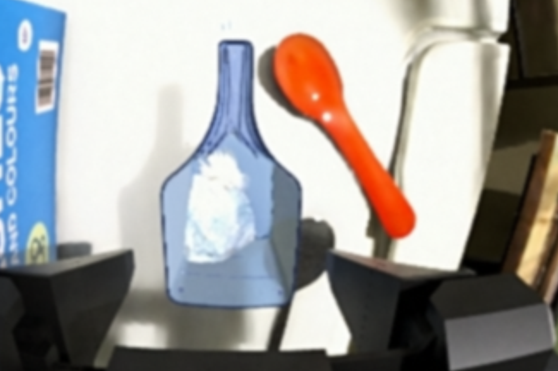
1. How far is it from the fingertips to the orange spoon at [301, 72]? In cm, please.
about 11.9 cm
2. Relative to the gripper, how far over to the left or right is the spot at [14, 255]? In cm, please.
left 11.3 cm
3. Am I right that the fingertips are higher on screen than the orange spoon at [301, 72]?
nope
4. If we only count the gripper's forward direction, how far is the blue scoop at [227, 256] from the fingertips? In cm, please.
about 5.5 cm
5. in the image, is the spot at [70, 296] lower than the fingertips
yep
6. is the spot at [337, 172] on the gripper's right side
yep
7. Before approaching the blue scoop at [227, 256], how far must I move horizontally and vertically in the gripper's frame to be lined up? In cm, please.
left 0.3 cm and down 2.9 cm
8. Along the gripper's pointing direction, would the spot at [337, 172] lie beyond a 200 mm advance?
nope
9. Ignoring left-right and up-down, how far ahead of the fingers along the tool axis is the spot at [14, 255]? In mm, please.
about 12 mm
